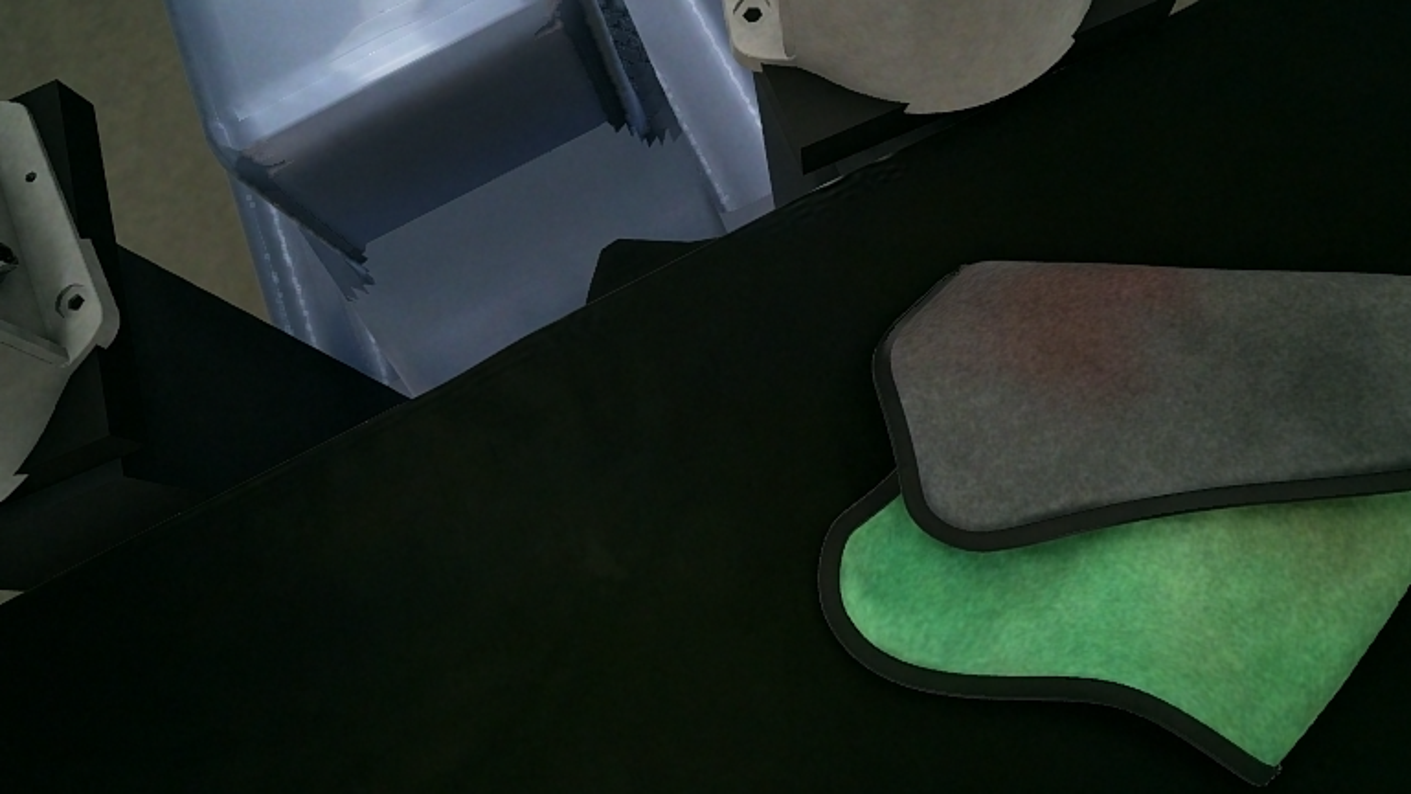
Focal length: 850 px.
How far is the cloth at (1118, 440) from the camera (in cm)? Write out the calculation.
Actual size ≈ 16.3 cm
Edges: (1109, 705), (1125, 264)
Size in the image = √((1125 − 1109)² + (705 − 264)²) = 441 px
Distance = focal length × actual size ÷ size in the image = 850 × 16.3 ÷ 441 = 31.4 cm
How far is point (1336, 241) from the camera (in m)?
0.338
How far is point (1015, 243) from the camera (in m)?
0.358
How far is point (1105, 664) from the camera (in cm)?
30.2
